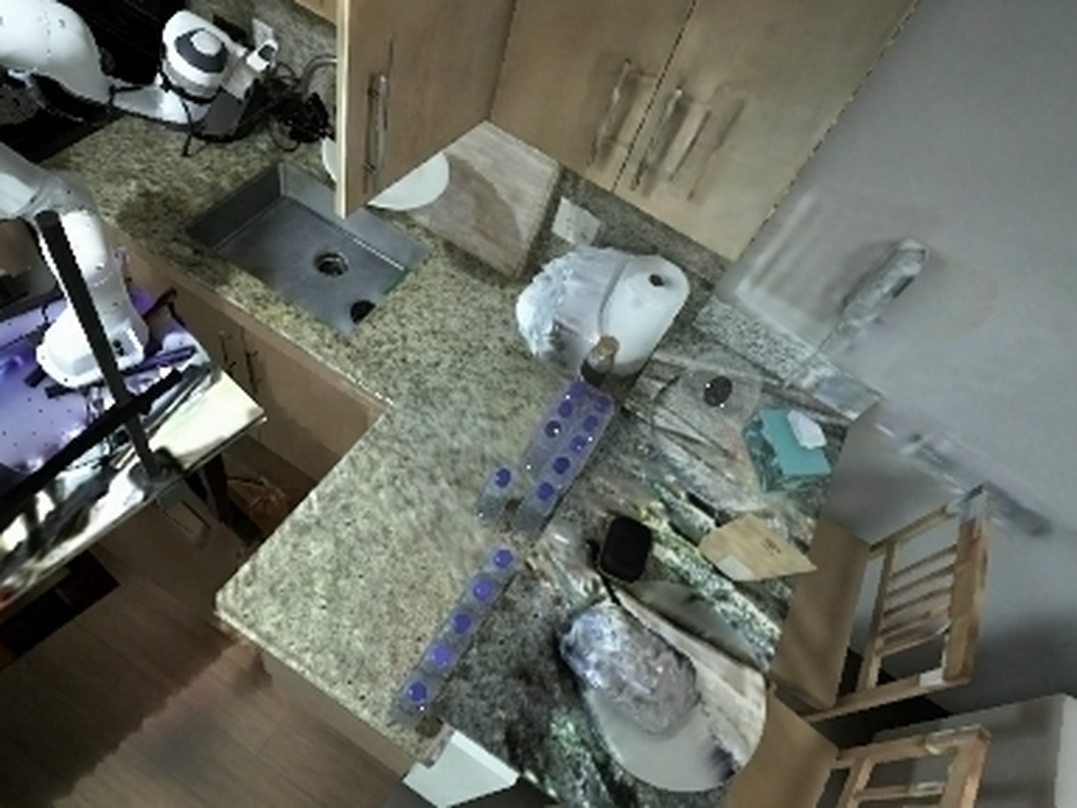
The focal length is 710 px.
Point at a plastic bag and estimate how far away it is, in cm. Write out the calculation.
Location: (652, 697)
Edge pixels: (574, 617), (686, 711)
Apparent size = sqrt((686 - 574)^2 + (711 - 617)^2) = 146 px
Real size ≈ 25.9 cm
Depth = focal length * real size / apparent size = 710 * 25.9 / 146 = 126.0 cm
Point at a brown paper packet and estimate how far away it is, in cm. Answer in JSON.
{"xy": [739, 551], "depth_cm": 140.5}
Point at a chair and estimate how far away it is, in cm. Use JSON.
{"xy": [797, 657], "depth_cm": 179.1}
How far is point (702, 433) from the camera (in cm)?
165.7
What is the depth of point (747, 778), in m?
1.611
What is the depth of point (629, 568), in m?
1.379
